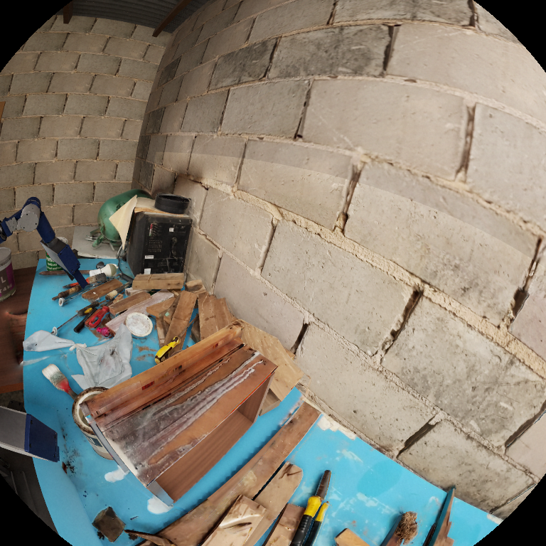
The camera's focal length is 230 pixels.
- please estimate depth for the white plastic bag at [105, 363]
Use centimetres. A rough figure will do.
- 45 cm
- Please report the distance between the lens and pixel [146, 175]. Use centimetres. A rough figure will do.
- 146 cm
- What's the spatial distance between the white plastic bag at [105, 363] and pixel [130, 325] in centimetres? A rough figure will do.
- 18 cm
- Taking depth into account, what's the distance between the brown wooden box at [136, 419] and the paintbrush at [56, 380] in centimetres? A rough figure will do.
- 39 cm
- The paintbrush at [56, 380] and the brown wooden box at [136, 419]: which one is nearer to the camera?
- the brown wooden box
